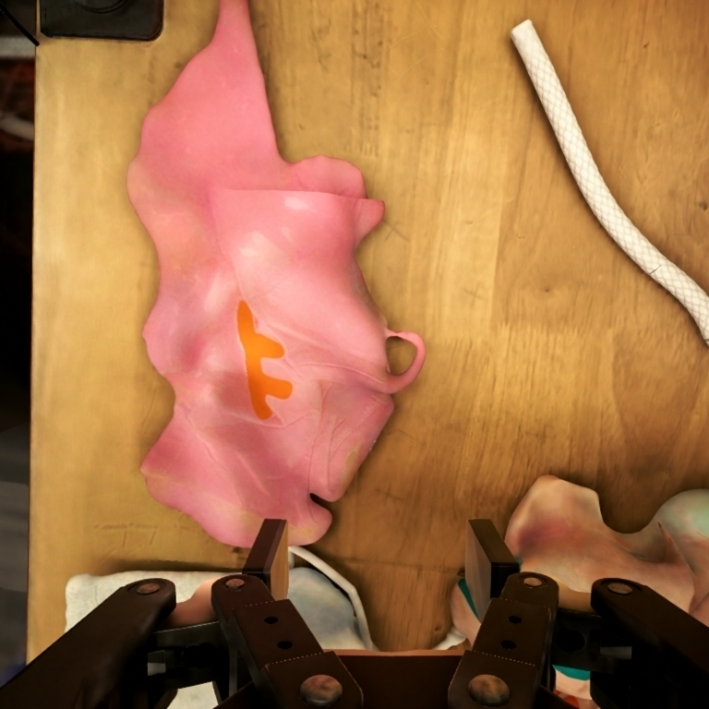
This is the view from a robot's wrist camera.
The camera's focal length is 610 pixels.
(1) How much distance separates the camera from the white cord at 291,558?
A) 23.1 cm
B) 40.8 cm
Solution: B) 40.8 cm
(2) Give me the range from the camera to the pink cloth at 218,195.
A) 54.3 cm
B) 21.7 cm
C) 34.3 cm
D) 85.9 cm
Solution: C) 34.3 cm
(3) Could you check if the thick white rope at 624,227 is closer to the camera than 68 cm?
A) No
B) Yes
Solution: B) Yes
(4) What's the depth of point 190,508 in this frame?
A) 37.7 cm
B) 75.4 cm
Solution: A) 37.7 cm
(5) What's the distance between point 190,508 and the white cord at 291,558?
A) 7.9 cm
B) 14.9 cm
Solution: A) 7.9 cm
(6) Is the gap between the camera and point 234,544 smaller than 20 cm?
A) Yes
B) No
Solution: B) No
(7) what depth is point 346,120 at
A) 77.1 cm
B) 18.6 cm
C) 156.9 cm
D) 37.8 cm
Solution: D) 37.8 cm
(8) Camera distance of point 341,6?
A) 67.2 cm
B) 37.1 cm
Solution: B) 37.1 cm
